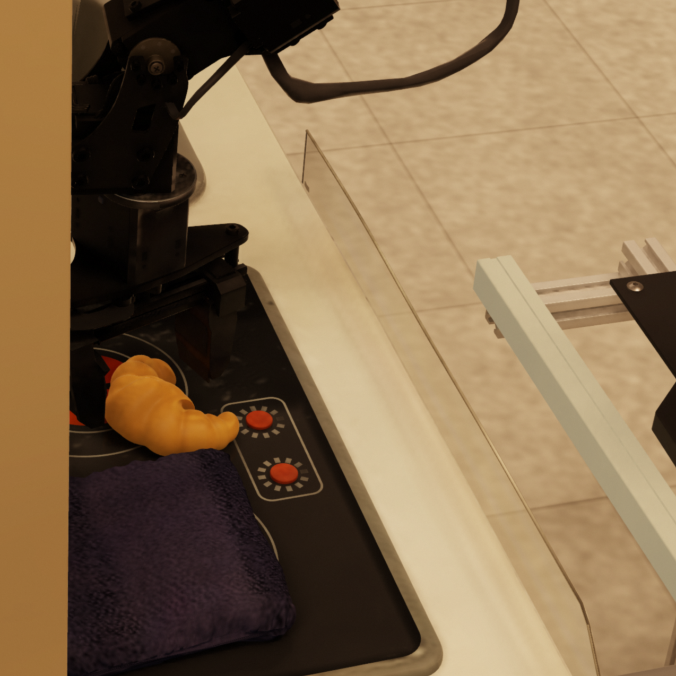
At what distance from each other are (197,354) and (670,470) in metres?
1.147

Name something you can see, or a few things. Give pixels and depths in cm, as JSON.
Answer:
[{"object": "orange yellow croissant", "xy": [137, 390], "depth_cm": 91.1}]

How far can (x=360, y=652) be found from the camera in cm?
83.5

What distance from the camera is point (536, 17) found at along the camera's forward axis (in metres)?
2.685

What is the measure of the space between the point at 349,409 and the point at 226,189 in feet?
0.595

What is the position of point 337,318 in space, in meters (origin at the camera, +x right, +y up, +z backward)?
(0.000, 0.009, -1.012)

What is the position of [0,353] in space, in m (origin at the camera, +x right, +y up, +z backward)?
(-0.103, -0.005, -0.657)

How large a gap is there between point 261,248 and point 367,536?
21.3cm

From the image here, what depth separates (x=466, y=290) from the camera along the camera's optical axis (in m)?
2.210

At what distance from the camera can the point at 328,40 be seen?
2.598 meters

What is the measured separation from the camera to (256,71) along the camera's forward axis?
252.6cm

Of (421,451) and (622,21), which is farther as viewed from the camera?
(622,21)

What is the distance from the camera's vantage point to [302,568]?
0.869m

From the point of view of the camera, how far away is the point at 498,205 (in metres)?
2.341

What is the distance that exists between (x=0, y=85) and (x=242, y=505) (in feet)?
1.012

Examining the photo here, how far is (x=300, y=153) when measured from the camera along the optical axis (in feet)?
7.849

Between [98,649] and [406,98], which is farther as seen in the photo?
[406,98]

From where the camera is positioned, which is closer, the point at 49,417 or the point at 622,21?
the point at 49,417
